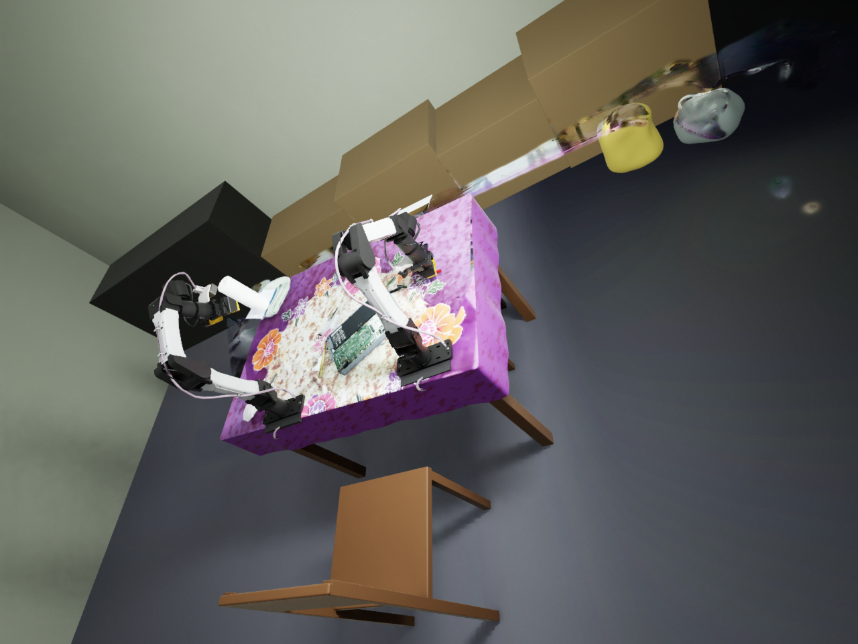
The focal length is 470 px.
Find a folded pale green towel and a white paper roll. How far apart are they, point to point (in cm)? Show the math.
Folded pale green towel: pixel (275, 304), depth ≈ 212.8 cm
White paper roll: pixel (259, 304), depth ≈ 208.8 cm
Offset across the image ≈ 5.6 cm
Depth offset = 212.8 − 208.8 = 4.0 cm
Distance = √(offset across the image² + depth offset²) = √(5.6² + 4.0²) = 6.9 cm
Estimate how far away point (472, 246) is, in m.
1.589
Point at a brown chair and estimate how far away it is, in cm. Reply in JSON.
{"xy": [373, 553], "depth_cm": 153.0}
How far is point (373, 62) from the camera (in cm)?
271.2
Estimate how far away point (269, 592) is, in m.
1.160
